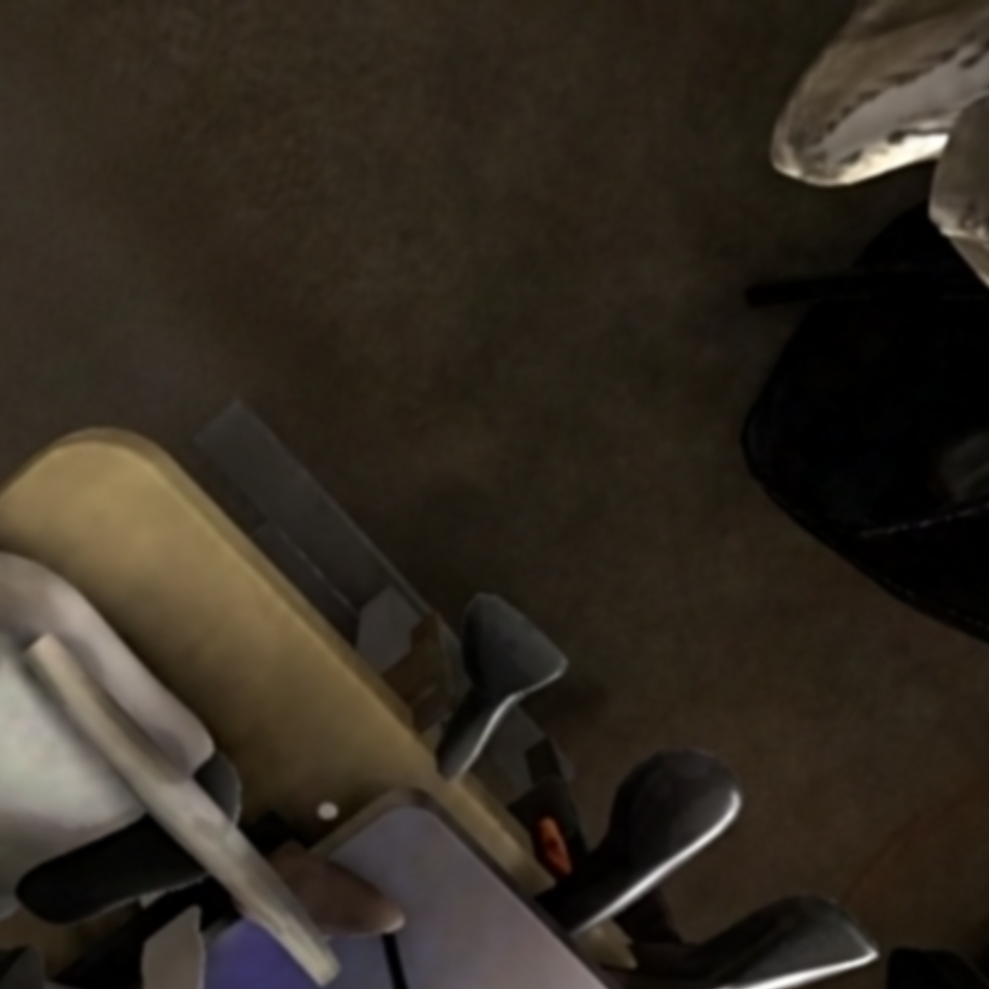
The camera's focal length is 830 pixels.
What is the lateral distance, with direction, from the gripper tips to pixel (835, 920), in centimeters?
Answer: 17.4 to the right
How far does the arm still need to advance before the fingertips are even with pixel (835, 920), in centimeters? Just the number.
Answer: 25.5
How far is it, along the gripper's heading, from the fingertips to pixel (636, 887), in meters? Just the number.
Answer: 0.240
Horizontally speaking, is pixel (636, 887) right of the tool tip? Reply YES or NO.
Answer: YES.
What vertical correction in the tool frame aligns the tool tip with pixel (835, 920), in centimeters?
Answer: 14.9 down
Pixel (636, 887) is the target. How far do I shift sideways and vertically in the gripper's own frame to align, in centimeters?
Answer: 8.1 to the right, 12.5 down
